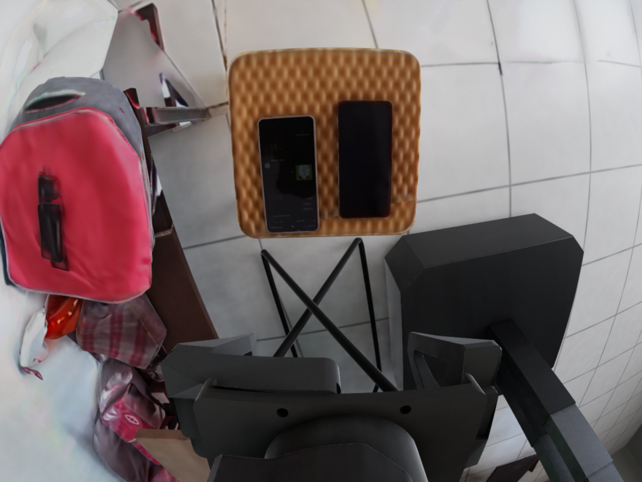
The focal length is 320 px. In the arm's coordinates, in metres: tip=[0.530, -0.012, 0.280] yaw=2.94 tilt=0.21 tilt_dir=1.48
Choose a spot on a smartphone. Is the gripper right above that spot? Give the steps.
Smartphone: pixel (290, 136)
Where the gripper would land: (321, 208)
Error right in the picture ≈ -0.042 m
Error up in the picture ≈ 0.106 m
Picture right, in the arm's axes = (cos(yaw), sin(yaw)) = (cos(2.94), sin(2.94)) = (-0.980, 0.200)
Picture up, in the arm's axes = (-sin(yaw), cos(yaw)) = (-0.200, -0.980)
Move = error right × picture right + error up × picture up = -0.042 × (-0.980, 0.200) + 0.106 × (-0.200, -0.980) = (0.020, -0.112) m
New position = tip + move = (0.530, -0.012) + (0.020, -0.112) = (0.550, -0.124) m
Distance to move = √(0.020² + (-0.112)²) = 0.114 m
Lined up (within 0.02 m)? 0.114 ≥ 0.02, so no
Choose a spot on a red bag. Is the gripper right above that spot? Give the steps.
Red bag: pixel (103, 190)
Where the gripper would land: (321, 208)
Error right in the picture ≈ -0.311 m
Error up in the picture ≈ 0.054 m
Picture right, in the arm's axes = (cos(yaw), sin(yaw)) = (cos(2.94), sin(2.94)) = (-0.980, 0.200)
Picture up, in the arm's axes = (-sin(yaw), cos(yaw)) = (-0.200, -0.980)
Move = error right × picture right + error up × picture up = -0.311 × (-0.980, 0.200) + 0.054 × (-0.200, -0.980) = (0.294, -0.115) m
New position = tip + move = (0.530, -0.012) + (0.294, -0.115) = (0.824, -0.127) m
Distance to move = √(0.294² + (-0.115)²) = 0.316 m
Lined up (within 0.02 m)? 0.316 ≥ 0.02, so no
